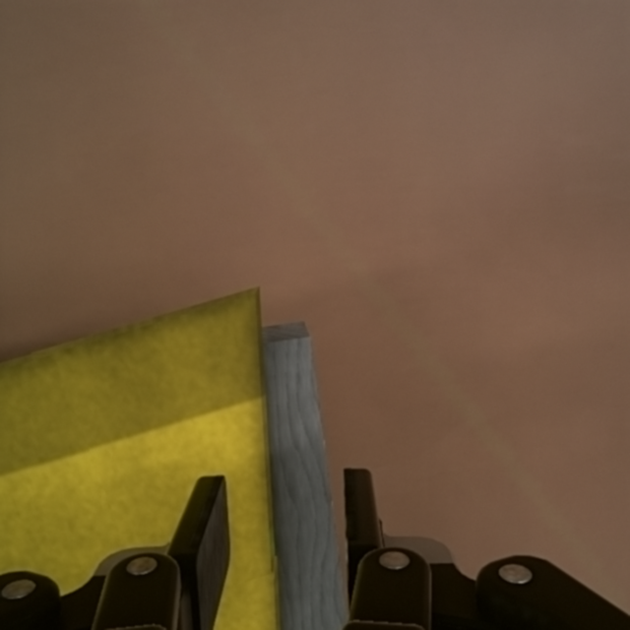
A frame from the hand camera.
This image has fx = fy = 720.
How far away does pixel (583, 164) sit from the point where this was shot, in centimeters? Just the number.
28.0

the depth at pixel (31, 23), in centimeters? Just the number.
25.0

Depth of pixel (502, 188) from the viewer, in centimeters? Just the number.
27.8

